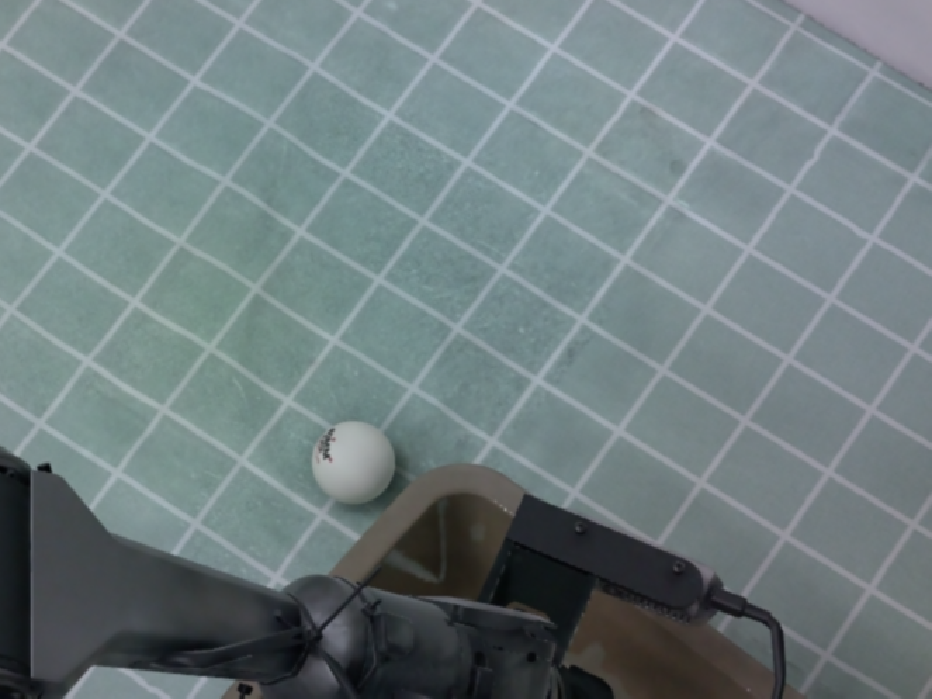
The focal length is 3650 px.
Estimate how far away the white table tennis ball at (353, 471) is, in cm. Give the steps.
Physical size ≈ 4.0 cm
Endpoints: (353, 420), (353, 503)
Size in the image = 503 - 420 = 83 px
Distance = focal length · physical size / size in the image = 3650 · 4.0 / 83 = 175.9 cm
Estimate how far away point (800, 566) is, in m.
1.762
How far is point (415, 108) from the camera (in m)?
1.872
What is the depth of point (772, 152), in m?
1.853
